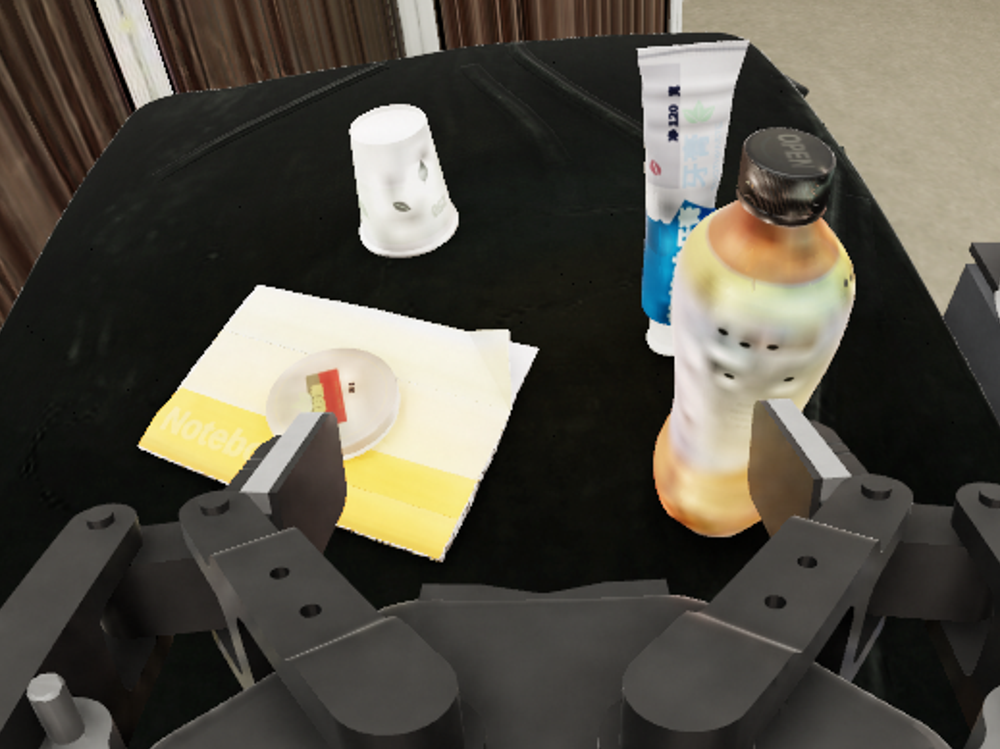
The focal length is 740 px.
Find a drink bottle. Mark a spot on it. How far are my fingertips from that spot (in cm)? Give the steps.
Where the fingertips would meet: at (545, 439), depth ≈ 15.5 cm
Drink bottle: at (727, 282), depth ≈ 23.8 cm
Forward = object depth - fingertip depth = 23.8 - 15.5 = 8.3 cm
Right of the fingertips ≈ 6.4 cm
Down from the fingertips ≈ -3.8 cm
Distance = √(forward² + right² + down²) = √(8.3² + 6.4² + (-3.8)²) = 11.1 cm
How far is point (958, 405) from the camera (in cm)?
39.3
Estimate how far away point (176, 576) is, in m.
0.10
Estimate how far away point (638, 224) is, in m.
0.53
